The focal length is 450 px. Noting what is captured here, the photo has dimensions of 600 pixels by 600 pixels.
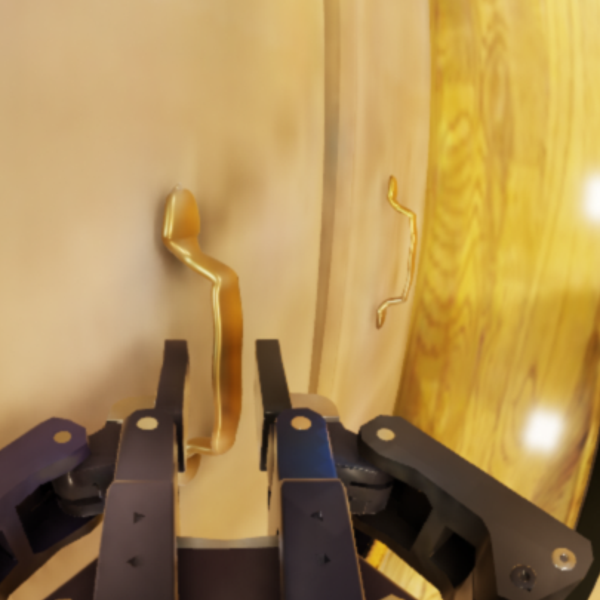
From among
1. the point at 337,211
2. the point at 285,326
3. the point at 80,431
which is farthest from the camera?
the point at 337,211

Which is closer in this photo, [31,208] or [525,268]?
[31,208]

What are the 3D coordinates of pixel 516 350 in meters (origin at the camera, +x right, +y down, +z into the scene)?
(0.350, 0.082, 0.675)

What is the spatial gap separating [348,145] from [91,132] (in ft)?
0.633

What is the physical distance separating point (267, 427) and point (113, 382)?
57 millimetres

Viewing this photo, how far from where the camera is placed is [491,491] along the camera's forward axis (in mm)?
81

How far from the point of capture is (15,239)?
0.305 feet

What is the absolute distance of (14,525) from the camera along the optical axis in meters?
0.068

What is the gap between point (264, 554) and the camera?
0.067m

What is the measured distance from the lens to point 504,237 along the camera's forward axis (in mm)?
643

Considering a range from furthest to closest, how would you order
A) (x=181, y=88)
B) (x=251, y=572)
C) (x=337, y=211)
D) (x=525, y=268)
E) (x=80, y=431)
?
1. (x=525, y=268)
2. (x=337, y=211)
3. (x=181, y=88)
4. (x=80, y=431)
5. (x=251, y=572)

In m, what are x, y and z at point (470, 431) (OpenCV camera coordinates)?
(0.304, 0.229, 0.740)

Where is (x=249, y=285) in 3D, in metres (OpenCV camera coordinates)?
(-0.022, -0.007, 0.199)

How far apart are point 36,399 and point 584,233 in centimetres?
70.3

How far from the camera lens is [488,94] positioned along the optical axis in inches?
23.41

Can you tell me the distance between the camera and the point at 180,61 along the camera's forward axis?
13.2 cm

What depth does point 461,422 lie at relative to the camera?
74.4 cm

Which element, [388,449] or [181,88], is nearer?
[388,449]

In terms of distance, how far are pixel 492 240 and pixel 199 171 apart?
23.71 inches

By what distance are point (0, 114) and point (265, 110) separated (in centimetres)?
12.3

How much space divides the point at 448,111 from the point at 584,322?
0.381 metres

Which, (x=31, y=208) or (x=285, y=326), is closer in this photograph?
(x=31, y=208)

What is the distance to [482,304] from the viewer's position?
0.684m
